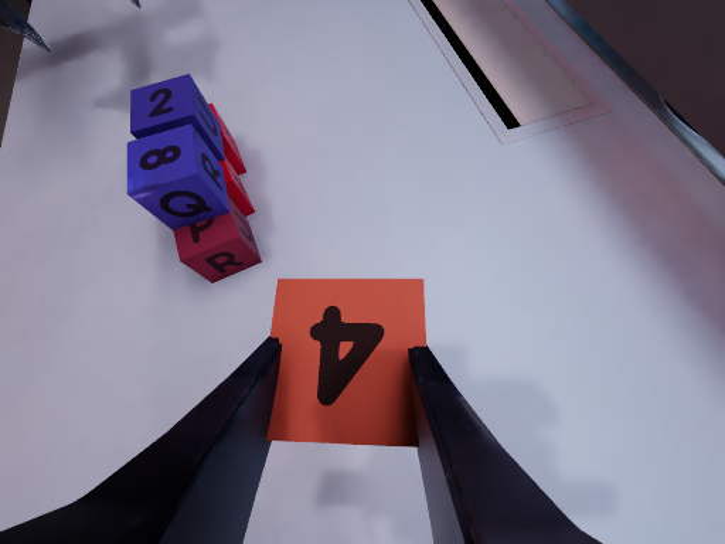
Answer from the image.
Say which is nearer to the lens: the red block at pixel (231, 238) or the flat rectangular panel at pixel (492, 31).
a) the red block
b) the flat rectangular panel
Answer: a
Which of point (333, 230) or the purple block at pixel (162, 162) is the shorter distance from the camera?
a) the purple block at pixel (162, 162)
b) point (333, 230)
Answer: a
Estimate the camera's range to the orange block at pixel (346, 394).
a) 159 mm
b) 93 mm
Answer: b
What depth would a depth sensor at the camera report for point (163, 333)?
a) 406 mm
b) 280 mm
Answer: b
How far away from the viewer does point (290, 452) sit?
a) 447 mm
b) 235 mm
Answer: b
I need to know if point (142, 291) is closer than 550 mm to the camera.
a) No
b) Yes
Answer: b
